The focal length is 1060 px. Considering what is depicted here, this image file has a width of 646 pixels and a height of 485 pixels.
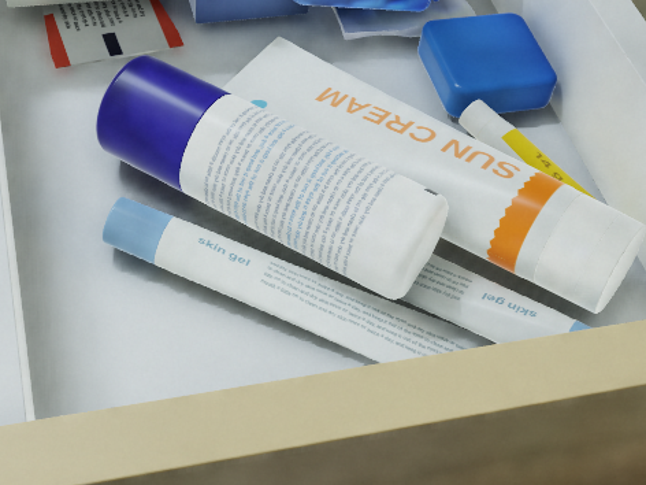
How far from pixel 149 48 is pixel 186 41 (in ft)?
0.05

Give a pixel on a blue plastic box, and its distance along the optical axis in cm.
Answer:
[511,63], 41.4 cm

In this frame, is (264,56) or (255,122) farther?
(264,56)

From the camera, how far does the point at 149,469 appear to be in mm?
217

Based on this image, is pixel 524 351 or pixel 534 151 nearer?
pixel 524 351

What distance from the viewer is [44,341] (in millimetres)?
328

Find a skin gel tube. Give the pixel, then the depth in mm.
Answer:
[143, 232], 339 mm

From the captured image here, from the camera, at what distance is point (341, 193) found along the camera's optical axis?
0.33 meters

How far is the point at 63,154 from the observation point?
1.245ft

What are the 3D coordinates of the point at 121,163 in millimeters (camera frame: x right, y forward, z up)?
(-73, 380, 28)

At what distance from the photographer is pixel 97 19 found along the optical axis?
423 mm

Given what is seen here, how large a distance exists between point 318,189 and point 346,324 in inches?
1.72

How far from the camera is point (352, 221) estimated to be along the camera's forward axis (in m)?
0.33

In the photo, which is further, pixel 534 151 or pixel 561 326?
pixel 534 151

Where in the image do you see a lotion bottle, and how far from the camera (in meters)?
(190, 122), 0.345 meters

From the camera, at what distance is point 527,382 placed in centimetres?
24.1

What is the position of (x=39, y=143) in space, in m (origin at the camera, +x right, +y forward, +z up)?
(-0.104, 0.382, 0.036)

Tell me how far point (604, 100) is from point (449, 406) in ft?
0.62

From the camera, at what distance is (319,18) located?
44.5cm

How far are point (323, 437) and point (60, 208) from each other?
0.567ft
